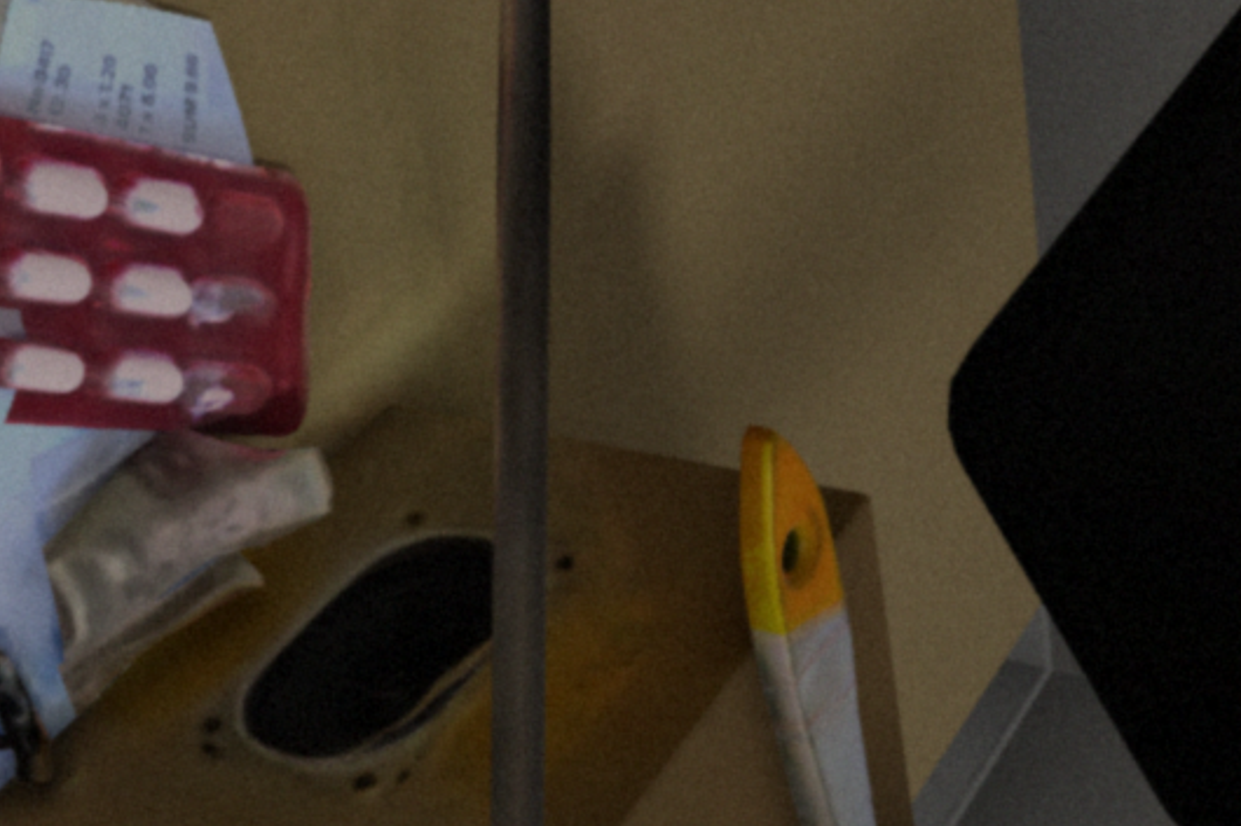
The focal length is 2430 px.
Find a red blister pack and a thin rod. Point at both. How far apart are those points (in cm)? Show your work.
Red blister pack: pixel (200, 326), depth ≈ 45.3 cm
Thin rod: pixel (513, 813), depth ≈ 9.0 cm
Gap across the image ≈ 6.8 cm
Depth gap = 45.3 - 9.0 = 36.3 cm
Total distance = √(gap across the image² + depth gap²) = √(6.8² + 36.3²) = 36.9 cm
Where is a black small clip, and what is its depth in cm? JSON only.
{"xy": [24, 738], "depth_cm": 42.6}
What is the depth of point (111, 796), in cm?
42.6
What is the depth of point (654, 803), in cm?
40.2
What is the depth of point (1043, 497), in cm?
6.1
